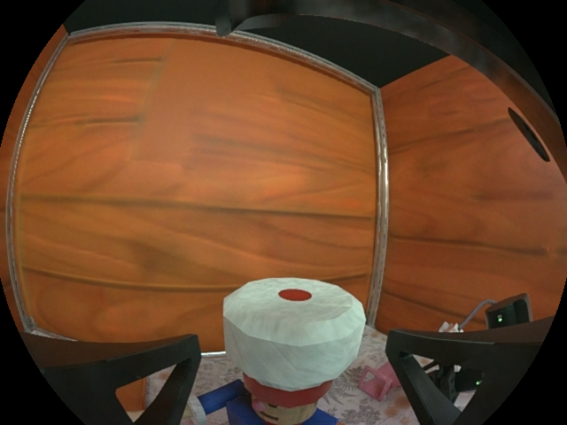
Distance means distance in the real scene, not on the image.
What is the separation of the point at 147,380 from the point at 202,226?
397mm

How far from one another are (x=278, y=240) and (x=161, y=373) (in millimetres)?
459

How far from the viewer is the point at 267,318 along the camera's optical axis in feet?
0.234

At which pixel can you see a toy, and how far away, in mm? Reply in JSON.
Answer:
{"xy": [320, 324], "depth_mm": 69}

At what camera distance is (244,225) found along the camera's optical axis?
1.616 ft

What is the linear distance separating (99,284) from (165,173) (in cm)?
33.6

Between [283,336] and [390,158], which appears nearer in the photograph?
[283,336]

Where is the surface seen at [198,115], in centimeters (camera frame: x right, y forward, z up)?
(-21.9, 44.1, 24.9)

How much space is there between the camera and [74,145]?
293 millimetres

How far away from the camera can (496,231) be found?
0.296 meters

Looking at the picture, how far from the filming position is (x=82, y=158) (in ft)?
1.014

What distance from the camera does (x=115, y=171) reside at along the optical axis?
0.356 m

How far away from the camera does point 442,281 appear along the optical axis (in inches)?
16.97

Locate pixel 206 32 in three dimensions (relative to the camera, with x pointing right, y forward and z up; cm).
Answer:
(-22.7, 39.1, 53.3)

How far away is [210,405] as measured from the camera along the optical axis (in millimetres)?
104

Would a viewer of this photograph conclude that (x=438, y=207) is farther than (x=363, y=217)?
No

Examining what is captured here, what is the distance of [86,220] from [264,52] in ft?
2.344

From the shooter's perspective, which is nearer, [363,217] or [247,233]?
[247,233]
